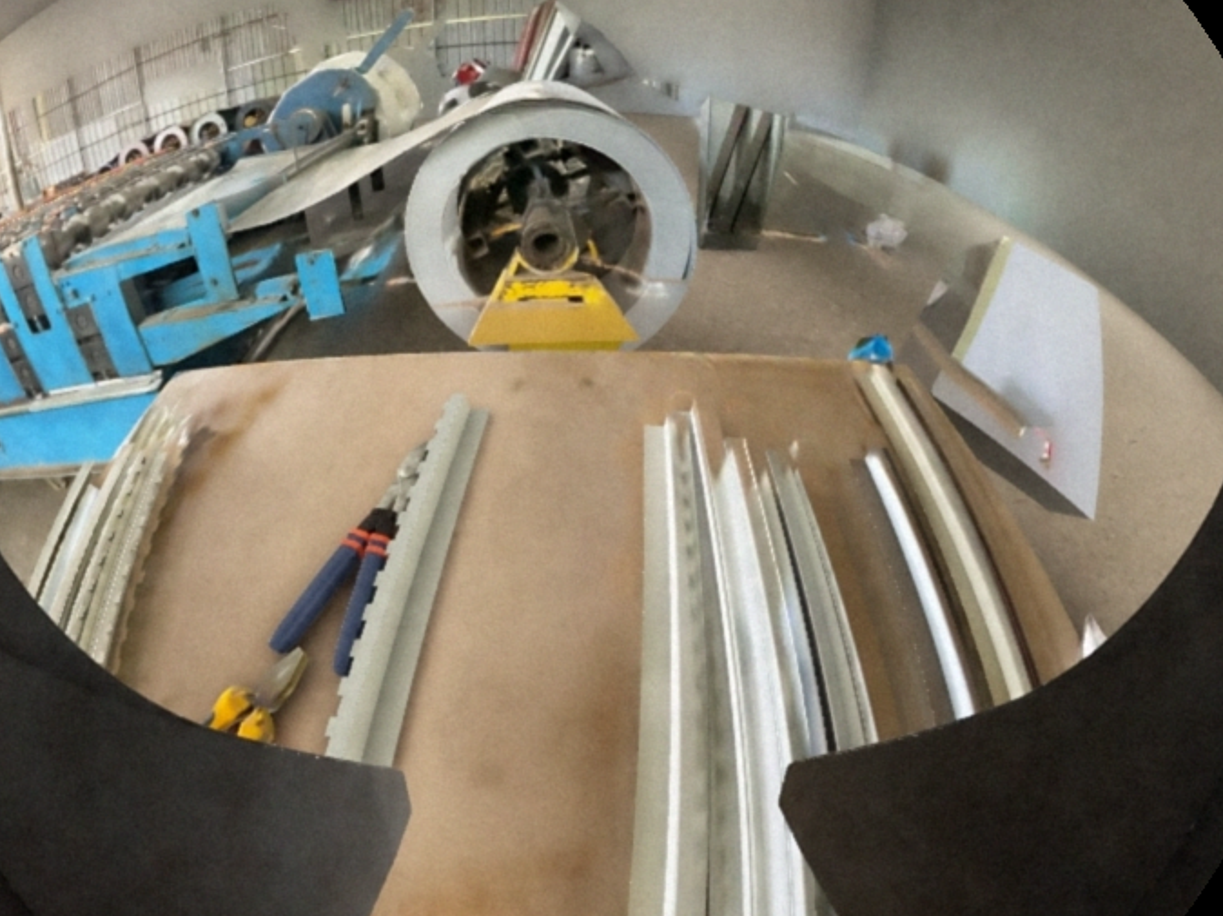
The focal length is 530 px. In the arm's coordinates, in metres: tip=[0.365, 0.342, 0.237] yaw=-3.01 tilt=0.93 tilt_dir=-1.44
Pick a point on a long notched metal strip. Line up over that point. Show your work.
Long notched metal strip: pixel (367, 688)
Spot straight below the gripper: (573, 861)
Error right in the image ≈ -0.141 m
Error up in the image ≈ 0.106 m
Image right, in the arm's axes = (cos(yaw), sin(yaw)) = (cos(-3.01), sin(-3.01)) = (-0.991, -0.131)
Image up, in the arm's axes = (-sin(yaw), cos(yaw)) = (0.131, -0.991)
Move = error right · image right + error up · image up = -0.141 · (-0.991, -0.131) + 0.106 · (0.131, -0.991) = (0.154, -0.087) m
New position = tip + move = (0.365, 0.342) + (0.154, -0.087) = (0.519, 0.255) m
Length of the move = √(0.154² + (-0.087)²) = 0.177 m
Already lined up (within 0.02 m)? 0.177 ≥ 0.02, so no
